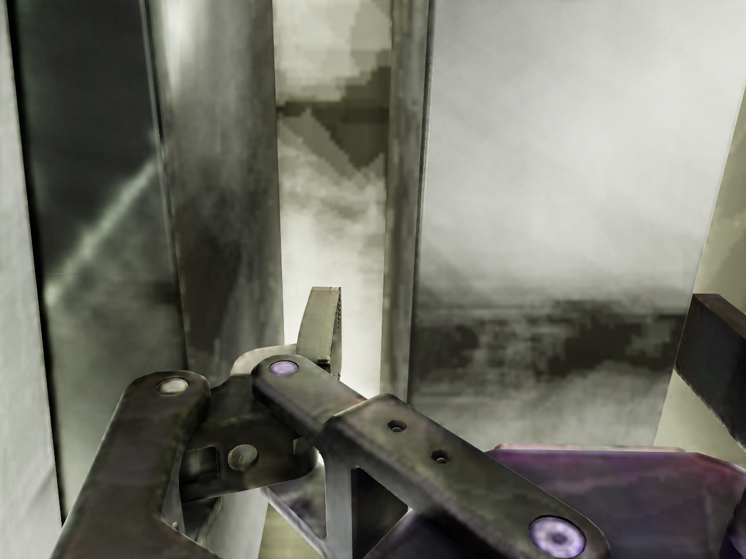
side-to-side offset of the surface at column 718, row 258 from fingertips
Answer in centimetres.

8.7 centimetres to the right, more or less.

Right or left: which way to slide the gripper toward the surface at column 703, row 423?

Right!

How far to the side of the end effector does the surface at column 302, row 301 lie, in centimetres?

I'd say 7.1 centimetres to the left.

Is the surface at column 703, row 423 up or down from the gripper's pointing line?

It's down in the gripper's frame.

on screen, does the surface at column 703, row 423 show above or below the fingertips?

In the frame, the surface at column 703, row 423 is below the fingertips.

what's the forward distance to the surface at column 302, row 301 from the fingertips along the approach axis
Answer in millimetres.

Still 134 millimetres.

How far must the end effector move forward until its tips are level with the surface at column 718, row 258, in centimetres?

Roughly 5.5 centimetres ahead of the tips.

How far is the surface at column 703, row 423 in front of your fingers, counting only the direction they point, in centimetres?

3.9 centimetres.

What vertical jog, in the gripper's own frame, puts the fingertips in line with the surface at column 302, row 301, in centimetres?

It's 5.9 centimetres down in the gripper's frame.

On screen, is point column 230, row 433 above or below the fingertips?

Point column 230, row 433 appears below the fingertips in the picture.

